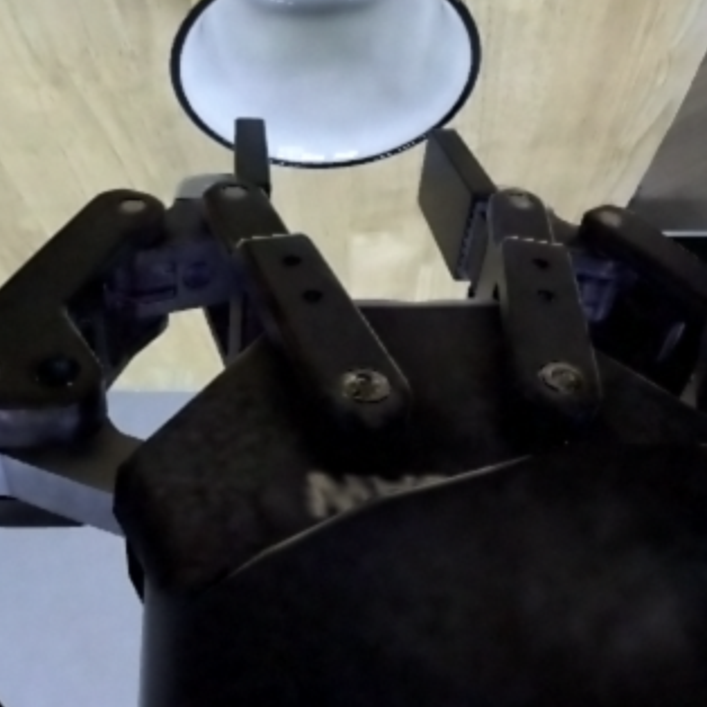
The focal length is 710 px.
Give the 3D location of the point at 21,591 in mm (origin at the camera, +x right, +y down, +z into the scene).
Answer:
(-767, 617, 1557)

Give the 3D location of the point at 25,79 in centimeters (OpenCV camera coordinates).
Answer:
(-16.0, -12.9, 30.2)

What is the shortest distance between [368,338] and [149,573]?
3.9cm

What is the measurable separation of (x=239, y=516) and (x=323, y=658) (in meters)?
0.032

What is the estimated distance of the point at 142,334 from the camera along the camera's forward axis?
0.126 metres

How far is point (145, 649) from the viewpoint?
0.067 meters

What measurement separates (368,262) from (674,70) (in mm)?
247

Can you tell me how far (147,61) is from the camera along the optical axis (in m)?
0.300

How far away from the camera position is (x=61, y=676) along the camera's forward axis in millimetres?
1491

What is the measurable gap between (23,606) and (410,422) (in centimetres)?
176.4

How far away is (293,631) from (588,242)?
0.351ft

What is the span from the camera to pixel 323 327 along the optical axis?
0.300ft

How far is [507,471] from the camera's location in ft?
0.171

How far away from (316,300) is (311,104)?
0.173 metres

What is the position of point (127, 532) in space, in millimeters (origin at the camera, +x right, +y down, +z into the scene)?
(-25, 21, 77)

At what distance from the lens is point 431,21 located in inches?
8.94

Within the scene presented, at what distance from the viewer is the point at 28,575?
1.572 m

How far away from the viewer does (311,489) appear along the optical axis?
3.11 inches
